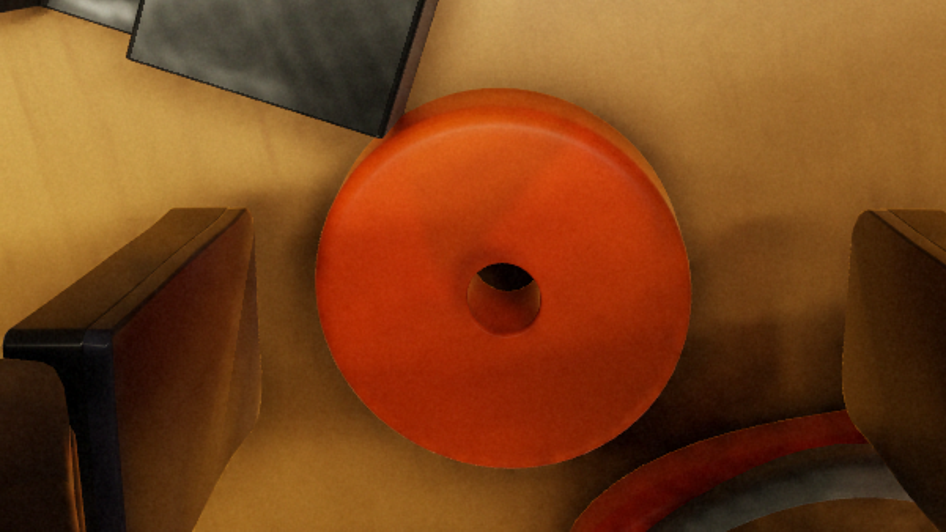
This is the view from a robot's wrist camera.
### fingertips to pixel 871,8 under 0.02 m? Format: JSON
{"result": false}

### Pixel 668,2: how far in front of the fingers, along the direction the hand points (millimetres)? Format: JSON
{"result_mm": 9}

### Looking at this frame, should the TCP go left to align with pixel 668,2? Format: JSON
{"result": false}

